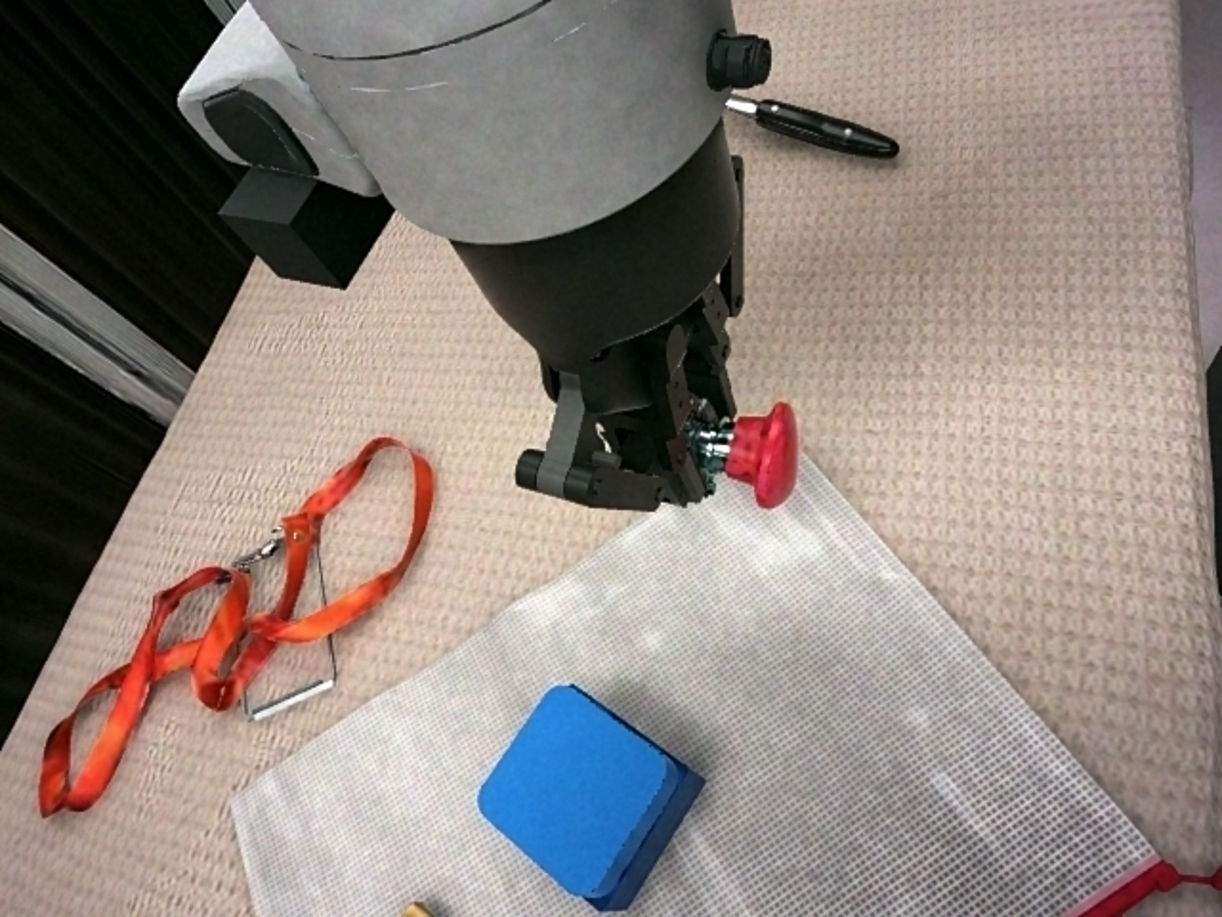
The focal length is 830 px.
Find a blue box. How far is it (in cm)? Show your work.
Pixel: (571, 765)
Edges: (510, 745), (662, 851)
Apparent size = sqrt((662 - 510)^2 + (851 - 745)^2) = 185 px
Physical size: about 7.8 cm
Depth = focal length * physical size / apparent size = 830 * 7.8 / 185 = 35.0 cm
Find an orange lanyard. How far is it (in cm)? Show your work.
Pixel: (291, 631)
Edges: (38, 788), (431, 508)
Apparent size = sqrt((431 - 38)^2 + (788 - 508)^2) = 483 px
Physical size: about 26.9 cm
Depth = focal length * physical size / apparent size = 830 * 26.9 / 483 = 46.2 cm
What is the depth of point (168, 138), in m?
0.761
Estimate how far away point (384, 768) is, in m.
0.410
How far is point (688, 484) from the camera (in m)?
0.313
